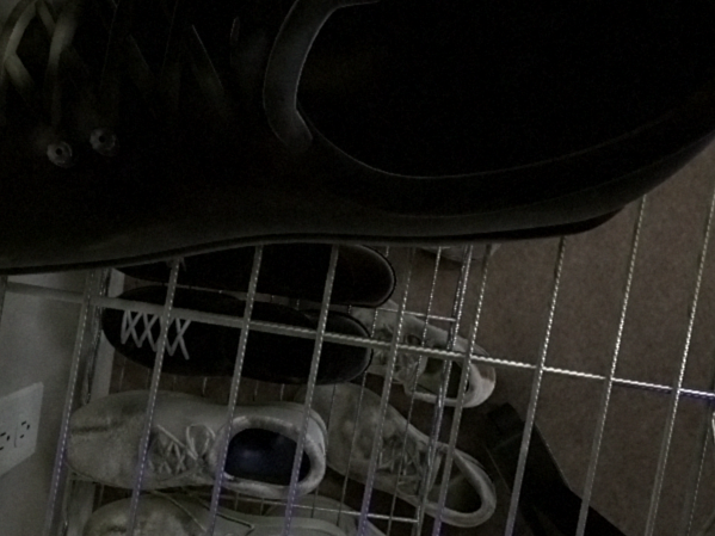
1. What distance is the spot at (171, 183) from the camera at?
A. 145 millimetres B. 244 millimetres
A
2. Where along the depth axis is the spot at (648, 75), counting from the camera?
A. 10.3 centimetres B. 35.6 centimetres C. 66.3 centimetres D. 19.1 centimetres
D
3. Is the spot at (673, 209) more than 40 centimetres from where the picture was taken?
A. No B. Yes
B
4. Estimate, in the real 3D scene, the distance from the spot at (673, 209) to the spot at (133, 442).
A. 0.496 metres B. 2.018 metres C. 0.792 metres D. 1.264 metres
C
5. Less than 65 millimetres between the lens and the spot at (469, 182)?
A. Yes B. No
B
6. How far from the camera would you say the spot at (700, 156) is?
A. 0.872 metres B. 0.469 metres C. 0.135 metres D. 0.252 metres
A
